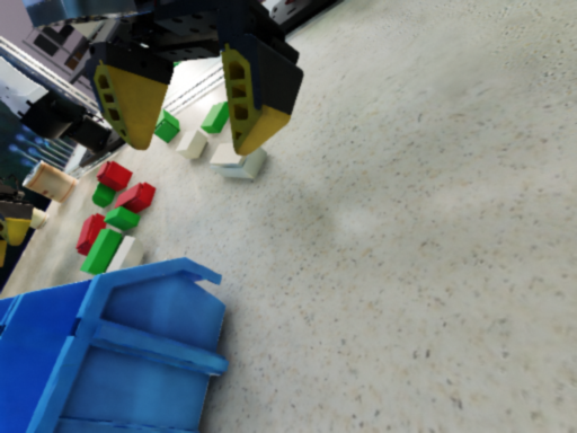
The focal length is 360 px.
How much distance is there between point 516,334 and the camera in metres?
0.167

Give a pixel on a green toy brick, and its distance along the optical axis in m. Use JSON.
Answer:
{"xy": [215, 118], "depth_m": 0.473}

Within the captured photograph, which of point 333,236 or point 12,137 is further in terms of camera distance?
point 12,137

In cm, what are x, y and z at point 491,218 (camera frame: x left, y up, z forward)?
(-11.4, -0.1, 20.0)

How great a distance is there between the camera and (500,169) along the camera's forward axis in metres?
0.210

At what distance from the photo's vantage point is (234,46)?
0.653 feet

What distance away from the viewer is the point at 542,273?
17.2cm

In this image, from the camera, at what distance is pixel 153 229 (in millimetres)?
469

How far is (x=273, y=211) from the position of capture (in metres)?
0.327

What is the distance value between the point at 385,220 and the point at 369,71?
0.547 ft

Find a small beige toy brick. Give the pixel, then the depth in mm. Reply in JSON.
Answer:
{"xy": [196, 144], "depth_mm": 472}

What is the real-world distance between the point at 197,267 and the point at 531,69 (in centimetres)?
26.5

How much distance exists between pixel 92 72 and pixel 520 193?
0.293 metres

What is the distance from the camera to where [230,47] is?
0.201 meters

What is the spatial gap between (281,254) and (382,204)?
0.302 feet

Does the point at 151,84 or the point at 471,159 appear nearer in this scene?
the point at 471,159

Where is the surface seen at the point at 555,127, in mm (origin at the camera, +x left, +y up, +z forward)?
(-150, 50, 202)

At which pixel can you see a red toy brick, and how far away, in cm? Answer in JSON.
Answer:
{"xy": [144, 192], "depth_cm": 51.1}

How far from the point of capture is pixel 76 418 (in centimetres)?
19.8

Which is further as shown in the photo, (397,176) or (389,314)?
(397,176)
